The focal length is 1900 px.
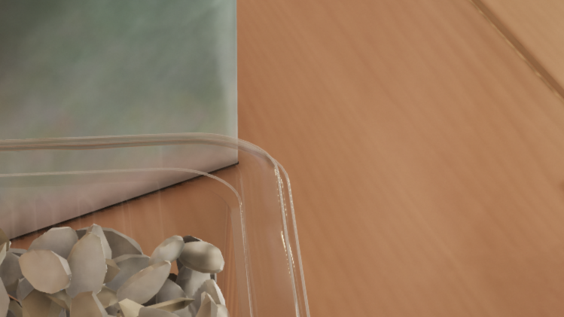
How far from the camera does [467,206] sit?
1.979ft

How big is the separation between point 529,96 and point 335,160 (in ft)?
0.277

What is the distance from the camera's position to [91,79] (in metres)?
0.576

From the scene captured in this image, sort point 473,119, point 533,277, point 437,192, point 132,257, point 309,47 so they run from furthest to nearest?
point 309,47
point 473,119
point 437,192
point 533,277
point 132,257

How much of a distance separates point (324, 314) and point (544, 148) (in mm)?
127

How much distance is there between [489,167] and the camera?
2.053 ft

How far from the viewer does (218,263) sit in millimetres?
485

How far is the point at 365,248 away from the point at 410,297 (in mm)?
30

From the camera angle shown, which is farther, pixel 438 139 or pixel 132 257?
pixel 438 139

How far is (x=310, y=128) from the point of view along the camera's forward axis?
0.650 meters

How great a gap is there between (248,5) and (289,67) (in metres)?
0.057

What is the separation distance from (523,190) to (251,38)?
0.479 ft

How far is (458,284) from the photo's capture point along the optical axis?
563 millimetres

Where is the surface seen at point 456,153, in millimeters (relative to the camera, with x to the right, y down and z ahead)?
(58, -2, 634)

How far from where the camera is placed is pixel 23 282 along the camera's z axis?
1.597 feet

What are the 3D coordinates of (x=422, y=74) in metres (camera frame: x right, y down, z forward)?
(0.051, -0.031, 0.687)

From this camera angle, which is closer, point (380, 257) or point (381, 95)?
point (380, 257)

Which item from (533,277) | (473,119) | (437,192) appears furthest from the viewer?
(473,119)

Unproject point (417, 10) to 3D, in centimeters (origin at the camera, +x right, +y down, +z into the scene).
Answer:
(5.3, -5.8, 73.7)

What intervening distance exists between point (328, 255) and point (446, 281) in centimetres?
3.7

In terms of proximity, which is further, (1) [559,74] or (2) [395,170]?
(1) [559,74]

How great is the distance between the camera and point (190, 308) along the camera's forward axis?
488 millimetres

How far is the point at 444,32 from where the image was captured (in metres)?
0.719
